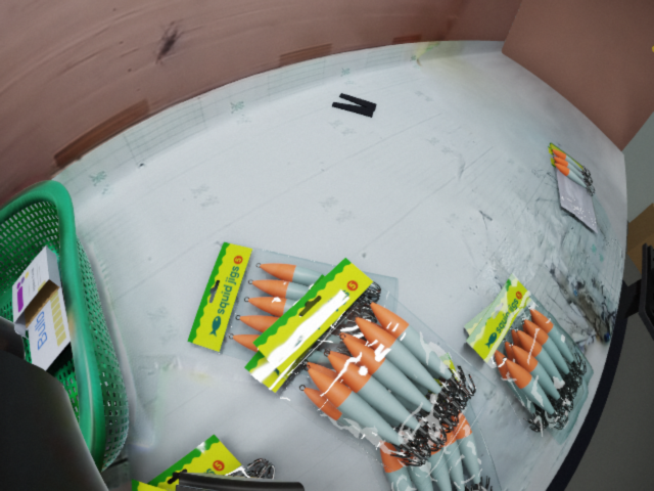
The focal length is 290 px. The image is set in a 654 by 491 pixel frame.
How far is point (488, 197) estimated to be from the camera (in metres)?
0.33

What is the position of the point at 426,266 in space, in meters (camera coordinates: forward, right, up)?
(0.271, 0.098, -0.021)

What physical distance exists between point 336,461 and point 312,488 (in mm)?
30

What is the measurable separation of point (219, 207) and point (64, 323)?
19.4 cm

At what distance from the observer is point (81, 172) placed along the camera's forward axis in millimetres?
237

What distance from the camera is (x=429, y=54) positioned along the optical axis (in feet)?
1.73

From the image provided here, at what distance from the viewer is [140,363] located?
19.5 cm

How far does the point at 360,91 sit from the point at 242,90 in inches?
7.76

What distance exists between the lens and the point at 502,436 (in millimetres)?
189

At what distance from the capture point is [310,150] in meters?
0.34

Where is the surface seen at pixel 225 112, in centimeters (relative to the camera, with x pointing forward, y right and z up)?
(33.6, -13.5, 17.7)

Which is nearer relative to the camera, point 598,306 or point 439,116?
point 598,306

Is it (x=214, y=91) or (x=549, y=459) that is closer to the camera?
(x=549, y=459)

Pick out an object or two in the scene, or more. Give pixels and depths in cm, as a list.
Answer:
- green plastic basket [83, 337]: 11.5 cm
- bagged jig pack [558, 391]: 17.9 cm

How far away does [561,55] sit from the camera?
1.904 feet

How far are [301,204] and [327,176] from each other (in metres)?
0.05

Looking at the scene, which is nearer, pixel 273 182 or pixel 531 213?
pixel 273 182

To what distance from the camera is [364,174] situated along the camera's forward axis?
0.32m
